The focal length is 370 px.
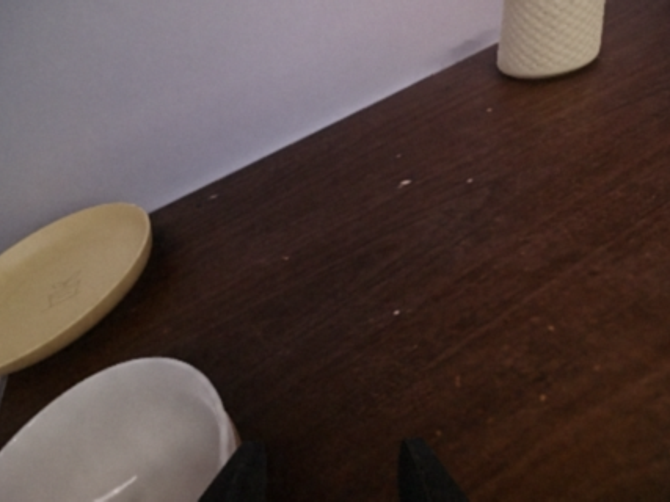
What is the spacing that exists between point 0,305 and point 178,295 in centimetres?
20.0

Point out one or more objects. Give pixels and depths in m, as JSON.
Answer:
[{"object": "beige plate", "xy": [36, 309], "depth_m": 0.342}]

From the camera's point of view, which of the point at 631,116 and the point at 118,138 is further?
the point at 118,138

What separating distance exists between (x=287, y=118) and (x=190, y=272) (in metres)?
0.253

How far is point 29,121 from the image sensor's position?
373 mm

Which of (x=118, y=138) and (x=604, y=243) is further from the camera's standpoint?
(x=118, y=138)

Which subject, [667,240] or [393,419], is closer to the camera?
[393,419]

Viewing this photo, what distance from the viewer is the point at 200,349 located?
26.2 cm

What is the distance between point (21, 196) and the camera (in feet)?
1.326

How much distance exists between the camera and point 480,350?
0.204 meters

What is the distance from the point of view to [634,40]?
40.4 cm

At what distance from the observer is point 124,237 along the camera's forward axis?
1.279 feet

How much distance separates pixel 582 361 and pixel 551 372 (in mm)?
17

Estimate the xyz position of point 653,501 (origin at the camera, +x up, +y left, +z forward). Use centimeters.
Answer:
(-9.7, -12.4, 14.2)

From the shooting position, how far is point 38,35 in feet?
1.123

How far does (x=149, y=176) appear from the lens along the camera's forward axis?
0.448 metres

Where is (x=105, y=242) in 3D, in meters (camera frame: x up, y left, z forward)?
(0.009, 0.241, 0.395)

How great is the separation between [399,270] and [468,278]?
1.84 inches
